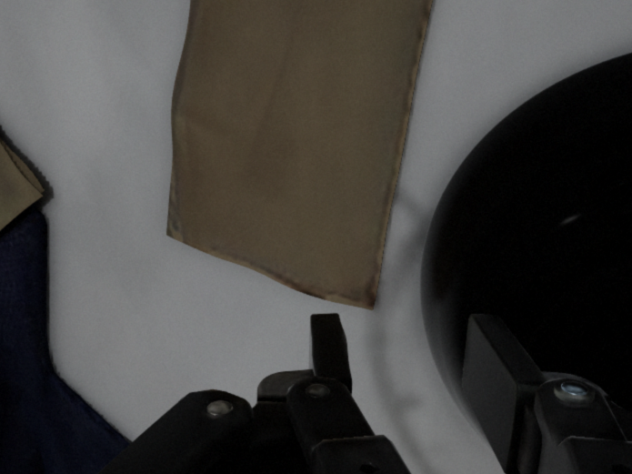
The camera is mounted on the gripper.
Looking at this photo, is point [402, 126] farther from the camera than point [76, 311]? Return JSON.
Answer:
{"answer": false}
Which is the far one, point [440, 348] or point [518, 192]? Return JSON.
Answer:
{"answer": "point [440, 348]"}
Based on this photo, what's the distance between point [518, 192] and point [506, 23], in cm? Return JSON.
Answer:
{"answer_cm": 6.3}
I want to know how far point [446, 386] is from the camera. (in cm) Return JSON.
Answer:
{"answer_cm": 29.0}
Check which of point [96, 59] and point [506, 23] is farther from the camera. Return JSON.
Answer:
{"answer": "point [96, 59]"}
